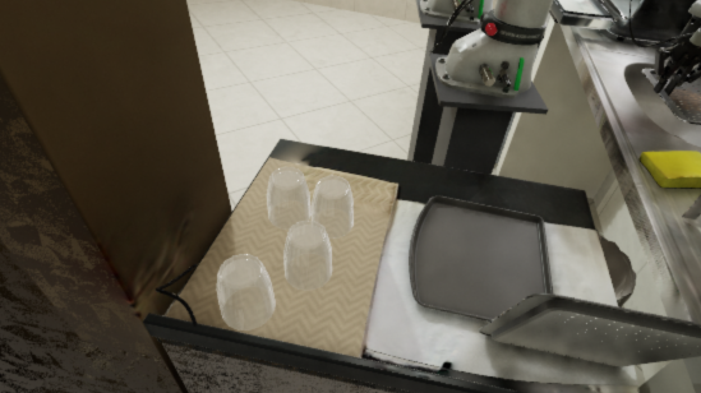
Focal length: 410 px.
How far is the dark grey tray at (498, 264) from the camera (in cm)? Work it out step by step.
Real size: about 25.0 cm
Edge pixels: (410, 247), (551, 276)
Apparent size = sqrt((551 - 410)^2 + (276 - 247)^2) = 144 px
Distance = focal length * real size / apparent size = 410 * 25.0 / 144 = 71.2 cm
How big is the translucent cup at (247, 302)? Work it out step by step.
Real size: about 11.2 cm
Edge pixels: (235, 255), (254, 329)
Apparent size = sqrt((254 - 235)^2 + (329 - 255)^2) = 76 px
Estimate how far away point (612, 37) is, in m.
1.289
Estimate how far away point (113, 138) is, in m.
0.443
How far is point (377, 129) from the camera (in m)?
2.350
